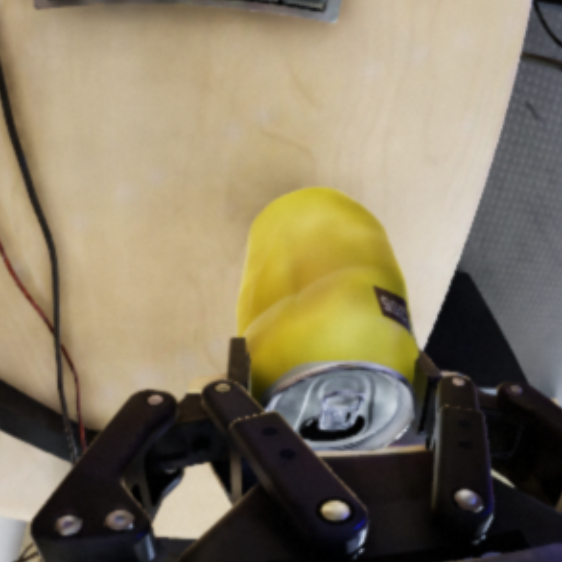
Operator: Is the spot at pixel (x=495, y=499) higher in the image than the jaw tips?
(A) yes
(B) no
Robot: (B)
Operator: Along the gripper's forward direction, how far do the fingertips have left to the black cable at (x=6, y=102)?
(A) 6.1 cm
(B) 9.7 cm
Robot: (A)
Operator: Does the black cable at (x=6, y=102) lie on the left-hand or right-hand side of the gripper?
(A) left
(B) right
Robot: (A)
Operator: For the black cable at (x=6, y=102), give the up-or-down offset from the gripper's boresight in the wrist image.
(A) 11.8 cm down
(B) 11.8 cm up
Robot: (B)
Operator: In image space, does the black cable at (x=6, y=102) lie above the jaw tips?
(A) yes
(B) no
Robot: (A)
